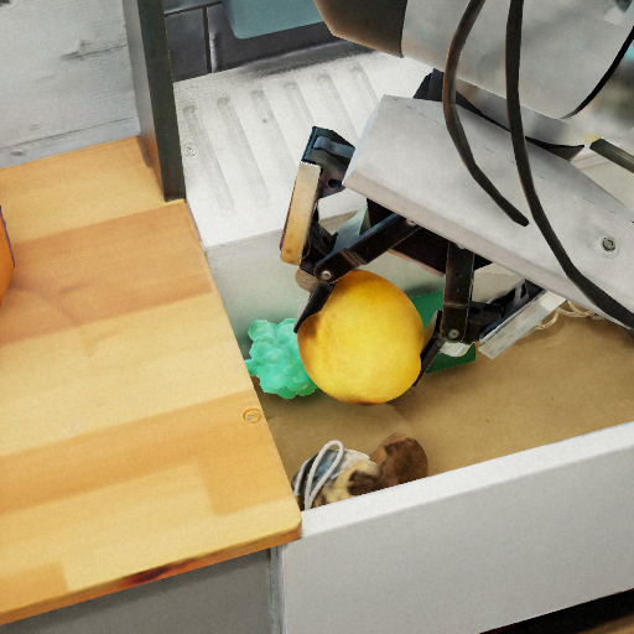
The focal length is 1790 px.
Input: For this photo, is the spot at pixel (347, 61) or the spot at pixel (98, 562) closer to the camera?
Output: the spot at pixel (98, 562)
Input: Find the depth of the yellow round toy at pixel (356, 346). A rough figure will do.
Output: about 85 cm
Input: Is the spot at pixel (348, 507) less than 110 cm from the camera? Answer yes or no.
Output: yes
Input: How long would a straight line from the spot at pixel (396, 320) to the yellow round toy at pixel (356, 346) be? A rough figure will do.
Output: about 2 cm
Input: How far is the spot at pixel (274, 78) from me, looking through this camera? A rough figure will do.
Output: about 95 cm
Input: Of the two, the spot at pixel (206, 284) and the spot at pixel (493, 9), which one is farther back?
Output: the spot at pixel (206, 284)
Input: What's the z-distance of the spot at pixel (396, 320) from the camera? A rough figure will do.
Output: about 86 cm
Input: need distance the spot at pixel (493, 9) to the spot at pixel (274, 78)
A rough figure will do.
Output: about 36 cm
